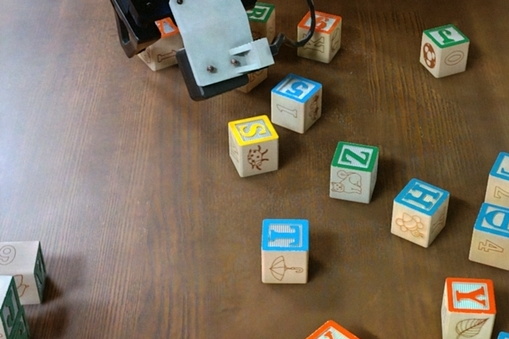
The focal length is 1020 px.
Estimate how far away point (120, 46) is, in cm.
88.0
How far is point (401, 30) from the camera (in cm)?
92.2
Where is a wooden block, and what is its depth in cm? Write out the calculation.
Location: (448, 58)
Endpoints: (441, 77), (447, 25)
Apparent size = sqrt((447 - 441)**2 + (77 - 25)**2) = 52 px
True size ~ 4.6 cm
Depth = focal length * true size / apparent size = 1020 * 4.6 / 52 = 90.2 cm
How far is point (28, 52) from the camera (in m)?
0.867
